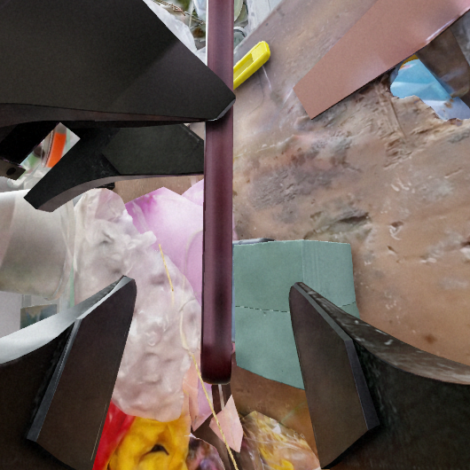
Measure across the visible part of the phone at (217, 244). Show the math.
True span ~ 1.1 cm
Edge pixels: (202, 244), (232, 245)
Span in pixels = sqrt((232 - 202)**2 + (245 - 244)**2) = 30 px
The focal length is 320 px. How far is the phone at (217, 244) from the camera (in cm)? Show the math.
Distance from the camera = focal length * true span / span in pixels = 320 * 1.1 / 30 = 11.7 cm
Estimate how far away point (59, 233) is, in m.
0.333
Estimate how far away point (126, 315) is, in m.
0.131
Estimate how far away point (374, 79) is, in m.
0.290
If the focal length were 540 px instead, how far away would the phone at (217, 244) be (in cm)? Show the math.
Distance from the camera = focal length * true span / span in pixels = 540 * 1.1 / 30 = 19.8 cm
